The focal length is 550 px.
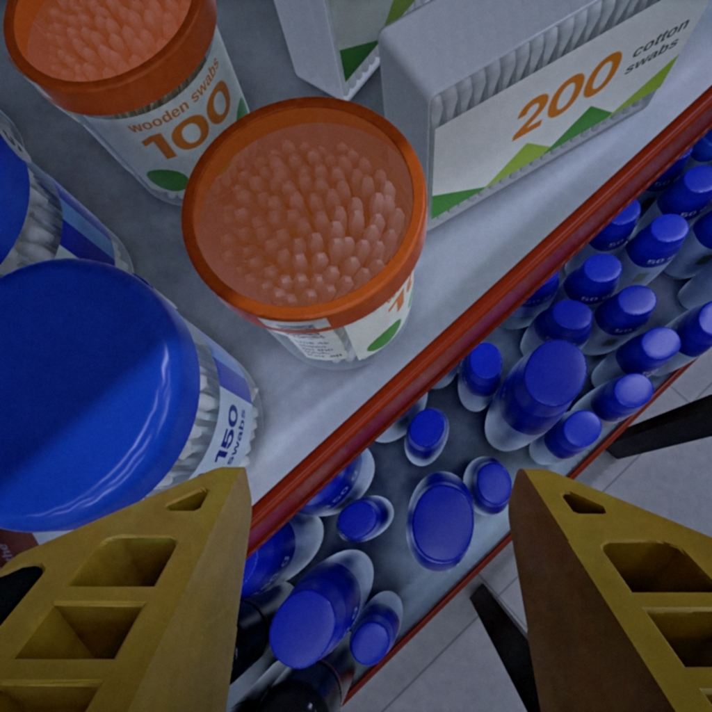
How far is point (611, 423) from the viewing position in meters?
0.449

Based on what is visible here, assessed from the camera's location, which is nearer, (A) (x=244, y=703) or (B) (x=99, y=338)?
(B) (x=99, y=338)

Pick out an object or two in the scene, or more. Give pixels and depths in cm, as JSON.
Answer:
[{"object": "blue capped bottle", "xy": [313, 617], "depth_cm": 32.4}]

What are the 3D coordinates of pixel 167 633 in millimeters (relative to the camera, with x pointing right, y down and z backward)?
(-22, 32, -63)

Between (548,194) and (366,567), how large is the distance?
1.065 feet

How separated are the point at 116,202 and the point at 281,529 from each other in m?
0.236

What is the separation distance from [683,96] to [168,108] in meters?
0.207

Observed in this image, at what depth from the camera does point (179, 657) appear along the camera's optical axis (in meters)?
0.067

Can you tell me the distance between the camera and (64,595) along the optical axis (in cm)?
6.7

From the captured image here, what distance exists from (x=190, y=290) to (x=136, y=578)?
16.4 cm

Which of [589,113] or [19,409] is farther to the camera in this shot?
[589,113]

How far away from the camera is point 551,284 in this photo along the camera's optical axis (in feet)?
1.467

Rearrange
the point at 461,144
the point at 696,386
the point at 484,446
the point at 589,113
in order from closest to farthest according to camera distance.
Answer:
the point at 461,144 < the point at 589,113 < the point at 484,446 < the point at 696,386

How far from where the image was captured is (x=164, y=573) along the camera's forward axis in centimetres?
7.1

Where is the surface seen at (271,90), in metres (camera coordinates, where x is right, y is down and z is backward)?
(-0.039, -0.123, -0.255)

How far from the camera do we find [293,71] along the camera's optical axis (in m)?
0.256

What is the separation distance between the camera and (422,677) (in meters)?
1.140

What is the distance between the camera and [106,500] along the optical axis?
0.128 metres
